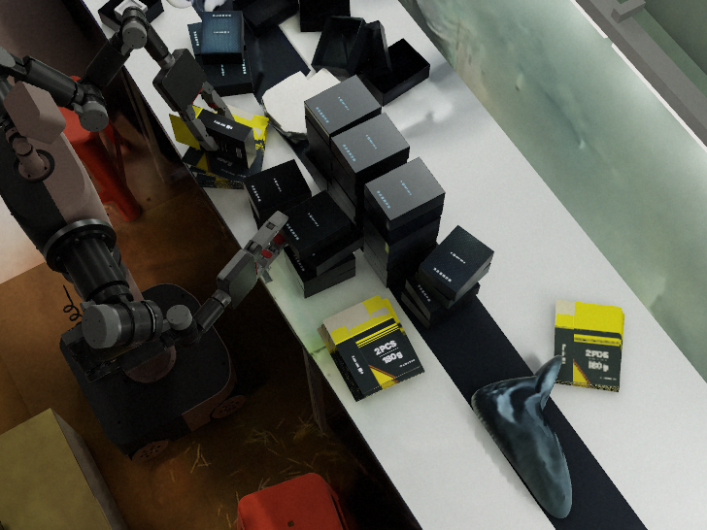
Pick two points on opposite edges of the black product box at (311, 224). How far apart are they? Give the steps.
True span ≈ 17.7 cm
Endpoints: (285, 240), (340, 208)
Span in the image = √((340 - 285)² + (240 - 208)²) = 64 px
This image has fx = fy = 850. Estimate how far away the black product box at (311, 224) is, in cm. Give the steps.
Depth = focal length × true span / span in the image = 850 × 17.7 / 64 = 235.1 cm
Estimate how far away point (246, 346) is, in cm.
324.7
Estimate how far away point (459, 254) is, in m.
2.312
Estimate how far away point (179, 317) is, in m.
2.104
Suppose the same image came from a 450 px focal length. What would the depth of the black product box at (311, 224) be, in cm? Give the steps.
Depth = focal length × true span / span in the image = 450 × 17.7 / 64 = 124.5 cm
